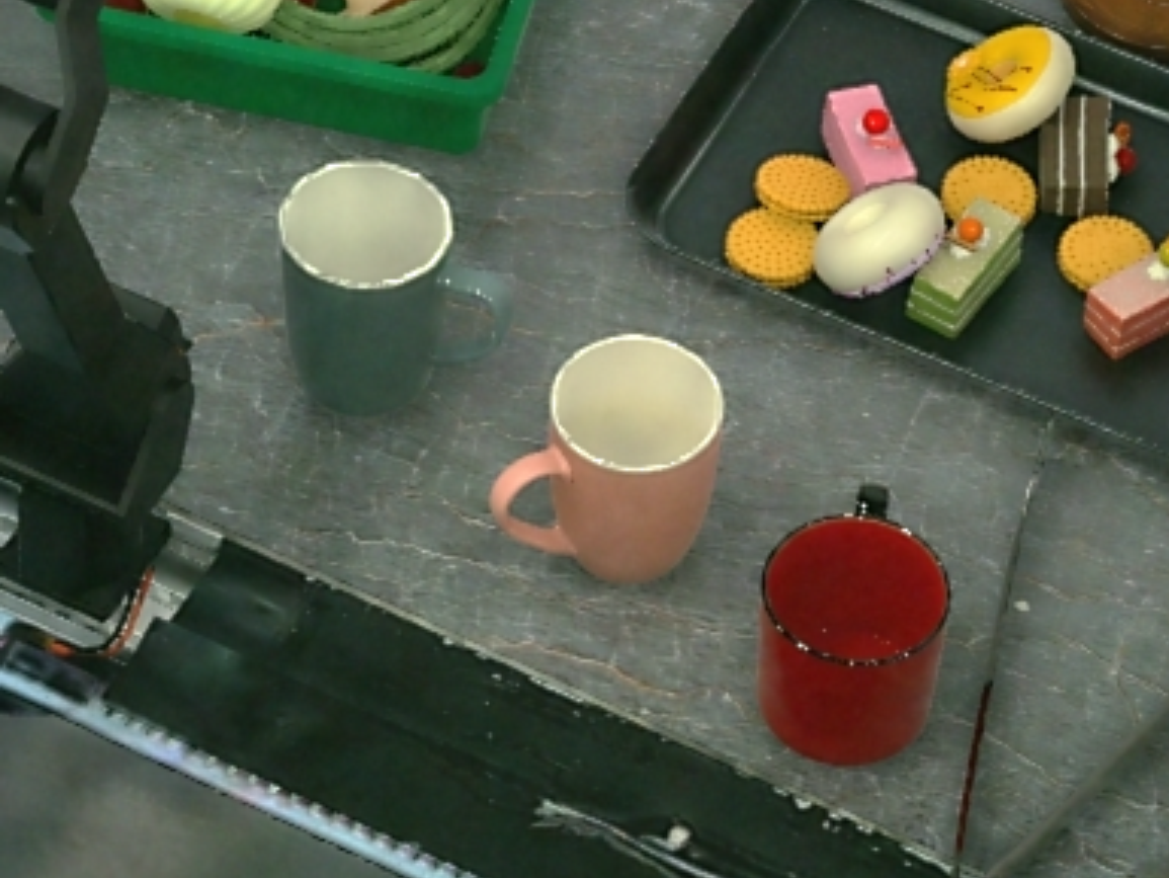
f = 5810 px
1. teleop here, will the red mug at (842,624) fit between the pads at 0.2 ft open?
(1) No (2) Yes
1
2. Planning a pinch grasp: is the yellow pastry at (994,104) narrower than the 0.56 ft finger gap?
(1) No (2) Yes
2
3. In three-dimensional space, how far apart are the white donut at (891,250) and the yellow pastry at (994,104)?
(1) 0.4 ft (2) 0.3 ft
1
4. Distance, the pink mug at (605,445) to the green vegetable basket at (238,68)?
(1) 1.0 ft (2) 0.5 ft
1
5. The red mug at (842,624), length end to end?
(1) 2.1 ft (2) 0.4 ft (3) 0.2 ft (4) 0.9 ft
2
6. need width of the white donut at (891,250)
0.2 ft
